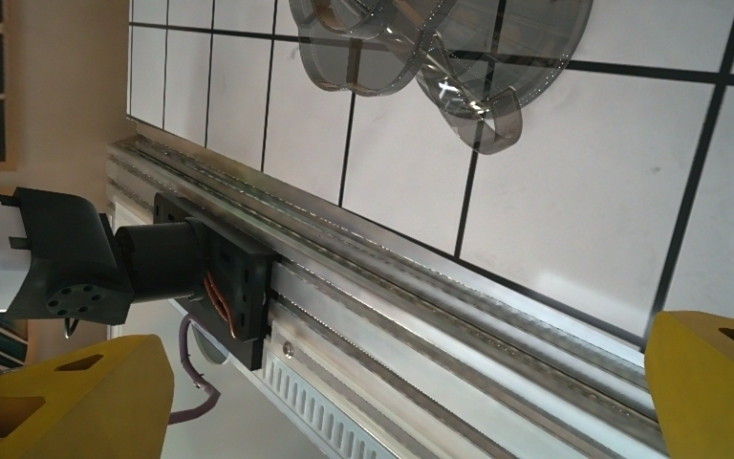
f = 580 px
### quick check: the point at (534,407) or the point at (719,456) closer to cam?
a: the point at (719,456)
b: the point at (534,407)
a: the point at (719,456)

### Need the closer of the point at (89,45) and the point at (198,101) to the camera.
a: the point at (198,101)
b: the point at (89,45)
a: the point at (198,101)

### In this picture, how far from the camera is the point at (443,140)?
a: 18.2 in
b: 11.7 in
b: 11.7 in

